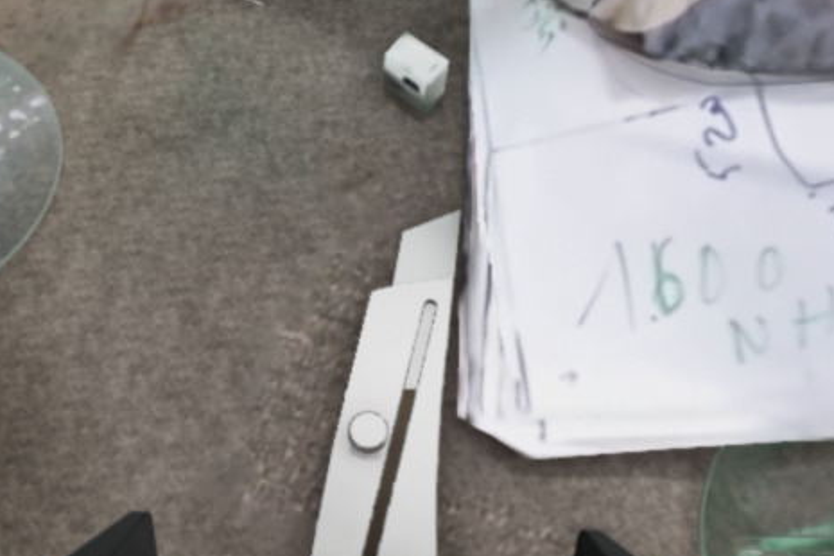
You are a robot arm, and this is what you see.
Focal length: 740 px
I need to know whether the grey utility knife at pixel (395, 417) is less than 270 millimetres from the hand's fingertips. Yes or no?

yes

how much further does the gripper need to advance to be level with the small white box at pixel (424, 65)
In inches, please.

9.6

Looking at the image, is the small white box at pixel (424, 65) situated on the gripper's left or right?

right

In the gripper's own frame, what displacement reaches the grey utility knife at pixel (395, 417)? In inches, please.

right 0.5, then down 2.5, then forward 5.2

